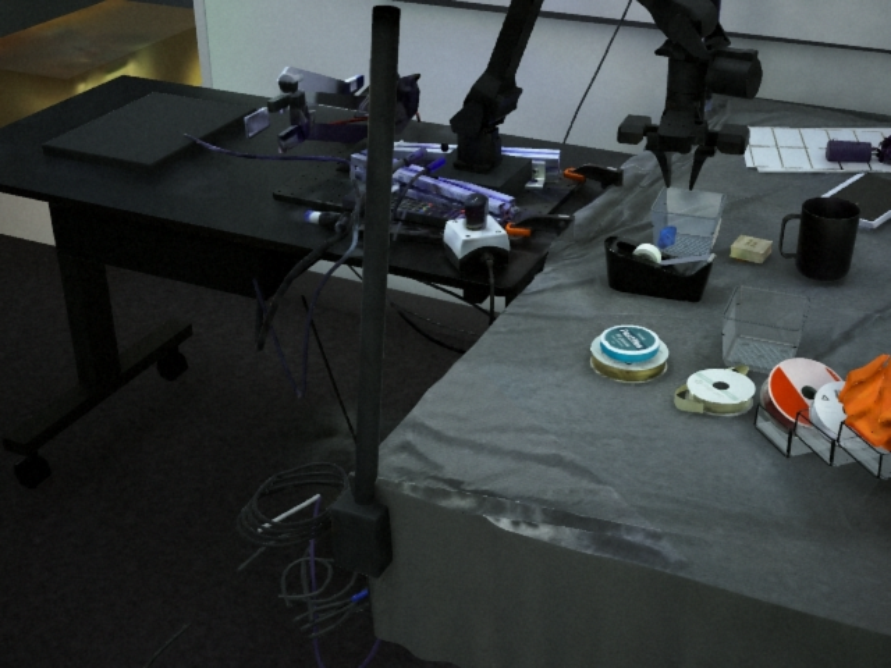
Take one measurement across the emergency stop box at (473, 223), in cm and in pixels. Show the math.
True span: about 11.1 cm
Opposite edges: (469, 195), (480, 268)
Span in the image = sqrt((480 - 469)^2 + (268 - 195)^2) = 74 px
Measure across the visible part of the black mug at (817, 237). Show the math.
True span: about 12.4 cm
Opposite edges: (809, 278), (825, 197)
Span in the image = sqrt((825 - 809)^2 + (278 - 197)^2) = 83 px
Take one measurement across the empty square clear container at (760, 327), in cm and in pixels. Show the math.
True span: about 9.6 cm
Opposite edges: (722, 322), (800, 337)
Span in the image = sqrt((800 - 722)^2 + (337 - 322)^2) = 79 px
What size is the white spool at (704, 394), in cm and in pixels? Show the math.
True span: about 10.0 cm
Opposite edges: (675, 398), (755, 388)
Span in the image = sqrt((755 - 675)^2 + (398 - 388)^2) = 81 px
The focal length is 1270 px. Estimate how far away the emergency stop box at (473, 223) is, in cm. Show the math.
Depth = focal length * true span / span in the image = 1270 * 11.1 / 74 = 190.5 cm
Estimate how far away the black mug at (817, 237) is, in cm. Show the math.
Depth = focal length * true span / span in the image = 1270 * 12.4 / 83 = 189.7 cm
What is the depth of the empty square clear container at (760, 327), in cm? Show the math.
Depth = focal length * true span / span in the image = 1270 * 9.6 / 79 = 154.3 cm
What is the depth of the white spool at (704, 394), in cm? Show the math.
Depth = focal length * true span / span in the image = 1270 * 10.0 / 81 = 156.8 cm
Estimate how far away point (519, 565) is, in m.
1.367
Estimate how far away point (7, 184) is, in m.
2.214
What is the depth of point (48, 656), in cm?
221.1
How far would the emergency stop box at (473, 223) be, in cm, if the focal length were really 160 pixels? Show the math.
Depth = focal length * true span / span in the image = 160 * 11.1 / 74 = 24.0 cm
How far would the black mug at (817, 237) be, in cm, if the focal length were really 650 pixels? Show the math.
Depth = focal length * true span / span in the image = 650 * 12.4 / 83 = 97.1 cm
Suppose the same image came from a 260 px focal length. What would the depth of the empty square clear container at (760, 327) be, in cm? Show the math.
Depth = focal length * true span / span in the image = 260 * 9.6 / 79 = 31.6 cm
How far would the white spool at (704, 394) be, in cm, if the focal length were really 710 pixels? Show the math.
Depth = focal length * true span / span in the image = 710 * 10.0 / 81 = 87.7 cm
